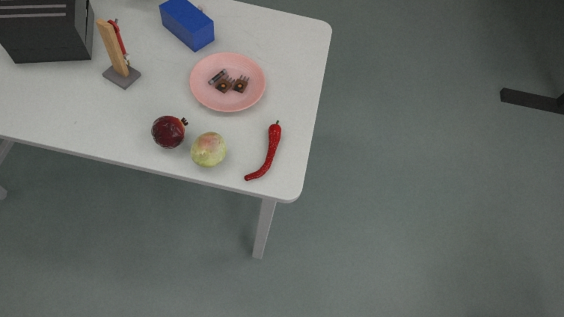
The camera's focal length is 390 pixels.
How far is the tool stand at pixel [117, 75] from me, looking through this camera (inches)? Round it. Just the number.

39

For the pink plate at pixel [206, 92] and the surface at [500, 170], which is farther from the camera?

surface at [500, 170]

Estimate how far the tool stand at pixel [117, 75] lies from the red chili pepper at pixel [272, 141] in the physical scene. In inches, please. Round it. Just the number.

17

